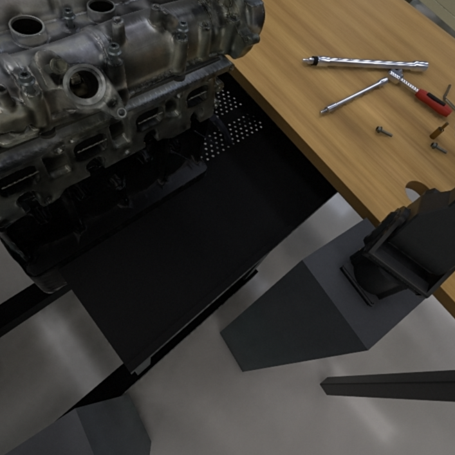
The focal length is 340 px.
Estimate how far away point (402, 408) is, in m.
1.12
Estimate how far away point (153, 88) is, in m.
0.39
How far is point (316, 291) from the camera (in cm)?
47.9
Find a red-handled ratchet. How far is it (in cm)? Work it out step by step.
Location: (425, 94)
Endpoints: (390, 70), (451, 113)
Size in the image = sqrt((451 - 390)^2 + (113 - 70)^2) = 75 px
True size ≈ 14.8 cm
Distance = focal length * true size / size in the image = 340 * 14.8 / 75 = 67.1 cm
